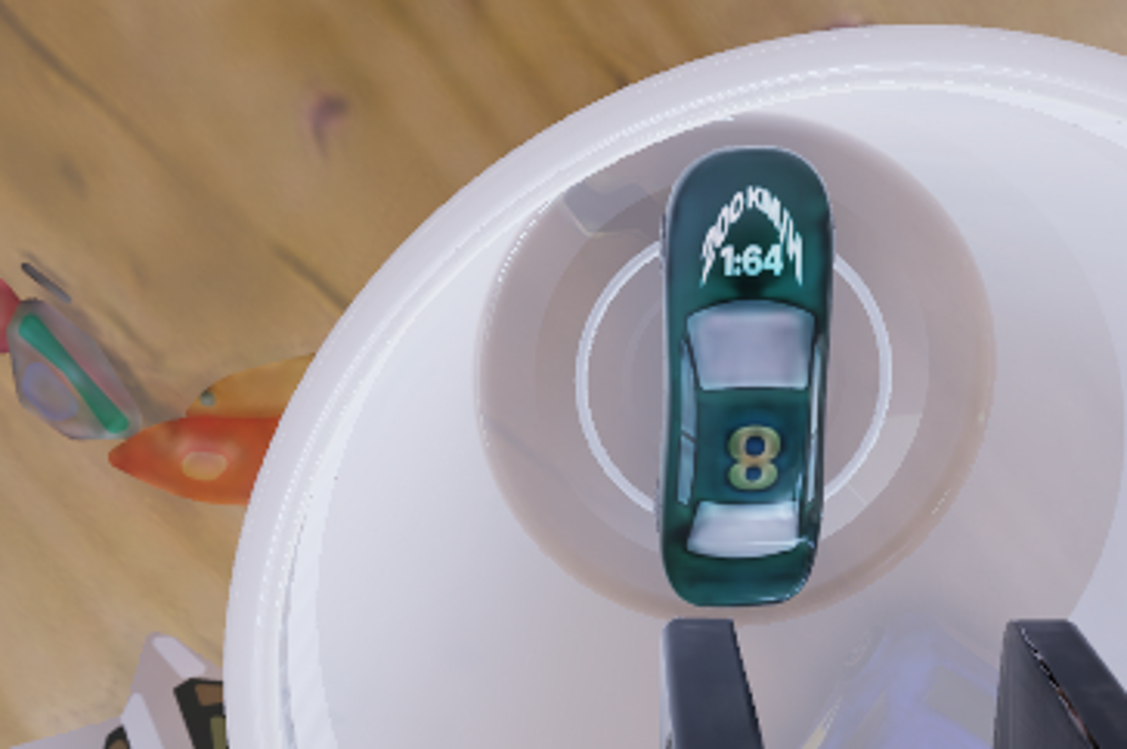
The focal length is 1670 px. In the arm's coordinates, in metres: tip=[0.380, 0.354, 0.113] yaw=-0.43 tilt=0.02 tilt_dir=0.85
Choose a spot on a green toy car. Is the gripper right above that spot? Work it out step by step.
Green toy car: pixel (750, 363)
Going straight down, the gripper lands at: (759, 464)
Gap right in the picture ≈ -0.002 m
Gap up in the picture ≈ 0.014 m
Picture right, in the arm's axes = (cos(yaw), sin(yaw)) = (cos(-0.43), sin(-0.43)) = (0.909, -0.417)
Picture up, in the arm's axes = (-sin(yaw), cos(yaw)) = (0.417, 0.909)
Move = gap right · picture right + gap up · picture up = -0.002 · (0.909, -0.417) + 0.014 · (0.417, 0.909) = (0.004, 0.014) m
Goal = tip + move = (0.380, 0.354) + (0.004, 0.014) = (0.384, 0.368) m
Length of the move = √(0.004² + 0.014²) = 0.015 m
Lined up (within 0.02 m)? 0.015 < 0.02, so yes
